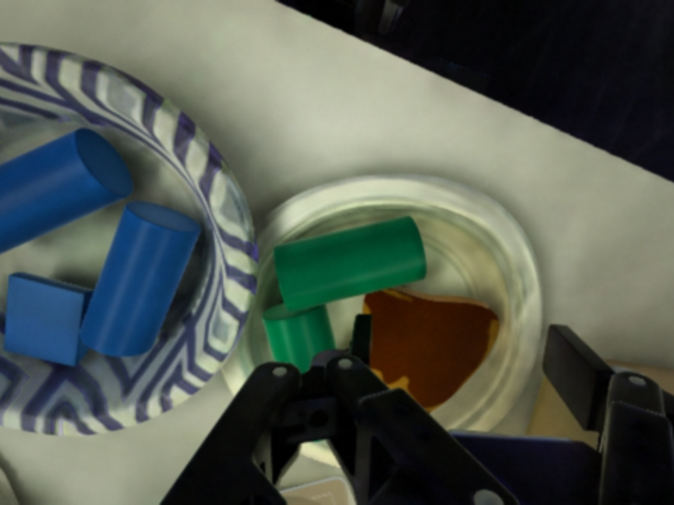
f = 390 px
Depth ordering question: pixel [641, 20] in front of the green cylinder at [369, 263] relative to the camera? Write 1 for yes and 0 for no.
0

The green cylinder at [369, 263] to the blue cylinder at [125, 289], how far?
9.7 cm

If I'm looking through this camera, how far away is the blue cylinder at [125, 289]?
15.9 cm

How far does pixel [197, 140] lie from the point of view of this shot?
14.0 cm

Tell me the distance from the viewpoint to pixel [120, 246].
15.7 cm

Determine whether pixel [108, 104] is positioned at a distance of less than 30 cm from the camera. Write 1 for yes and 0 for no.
1

